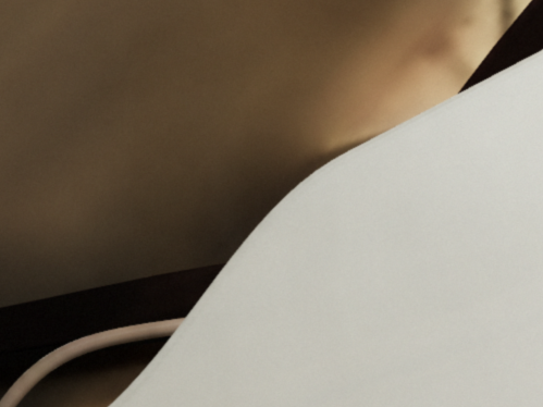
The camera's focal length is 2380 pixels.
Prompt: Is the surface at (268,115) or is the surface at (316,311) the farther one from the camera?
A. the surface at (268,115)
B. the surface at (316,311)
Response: A

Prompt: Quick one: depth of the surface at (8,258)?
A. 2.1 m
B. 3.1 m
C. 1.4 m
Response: C

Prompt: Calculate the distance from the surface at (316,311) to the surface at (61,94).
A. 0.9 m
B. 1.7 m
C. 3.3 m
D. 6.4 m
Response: A

